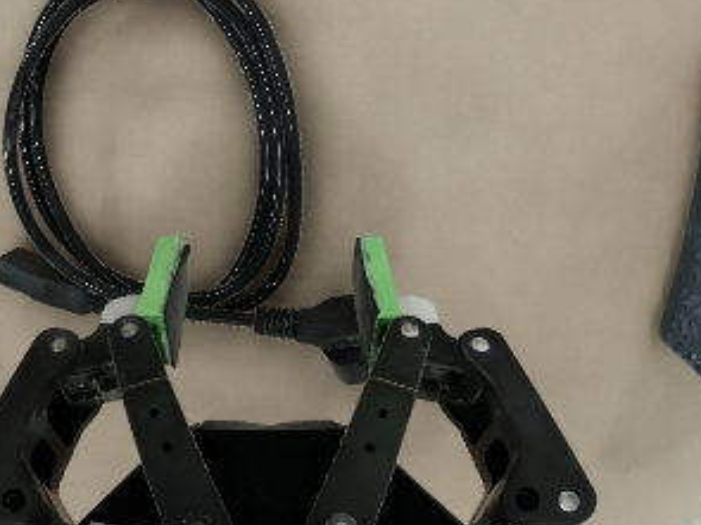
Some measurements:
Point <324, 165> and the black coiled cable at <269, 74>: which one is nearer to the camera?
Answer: black coiled cable at <269, 74>
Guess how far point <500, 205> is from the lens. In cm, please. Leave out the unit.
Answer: 22.3
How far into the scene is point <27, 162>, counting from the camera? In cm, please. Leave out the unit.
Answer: 17.2
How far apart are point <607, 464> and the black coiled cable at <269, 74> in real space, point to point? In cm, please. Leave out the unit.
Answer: 37.7
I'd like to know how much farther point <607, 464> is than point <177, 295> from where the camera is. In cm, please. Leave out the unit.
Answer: 19.2
